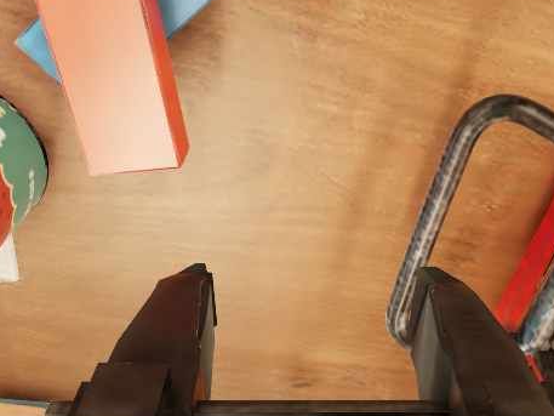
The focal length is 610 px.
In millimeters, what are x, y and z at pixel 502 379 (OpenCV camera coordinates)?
(41, 31, 110)

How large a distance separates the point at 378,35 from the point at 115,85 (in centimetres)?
8.8

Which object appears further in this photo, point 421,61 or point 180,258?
point 180,258

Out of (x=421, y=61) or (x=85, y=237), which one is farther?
(x=85, y=237)

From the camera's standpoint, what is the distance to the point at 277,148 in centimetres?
22.7

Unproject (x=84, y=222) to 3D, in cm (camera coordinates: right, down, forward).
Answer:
(-7.6, 0.5, 24.9)

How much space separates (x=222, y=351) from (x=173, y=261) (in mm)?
52

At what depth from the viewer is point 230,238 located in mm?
249

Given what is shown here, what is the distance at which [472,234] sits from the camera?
242 millimetres

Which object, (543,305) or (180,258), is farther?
(180,258)

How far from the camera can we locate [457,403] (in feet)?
0.360

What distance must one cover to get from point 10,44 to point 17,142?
0.033 metres

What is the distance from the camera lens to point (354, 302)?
0.263m

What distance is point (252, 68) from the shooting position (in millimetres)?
212

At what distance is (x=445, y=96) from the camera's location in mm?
213

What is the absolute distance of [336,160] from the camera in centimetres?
22.8
